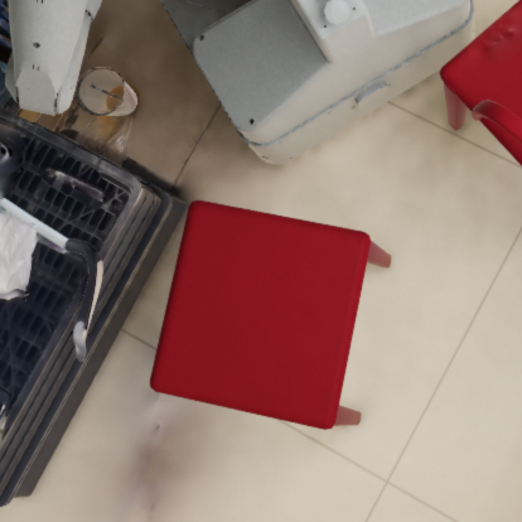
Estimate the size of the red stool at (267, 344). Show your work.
True size ≈ 33.8 cm
Opposite edges: (252, 413), (295, 218)
Apparent size = √((295 − 252)² + (413 − 218)²) = 200 px
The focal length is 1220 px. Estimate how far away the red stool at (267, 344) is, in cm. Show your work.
Depth = focal length × true size / apparent size = 1220 × 33.8 / 200 = 206.2 cm
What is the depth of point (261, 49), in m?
2.112
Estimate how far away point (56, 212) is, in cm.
217.7
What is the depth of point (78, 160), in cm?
219.1
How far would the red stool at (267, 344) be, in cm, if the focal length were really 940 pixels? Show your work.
Depth = focal length × true size / apparent size = 940 × 33.8 / 200 = 158.9 cm
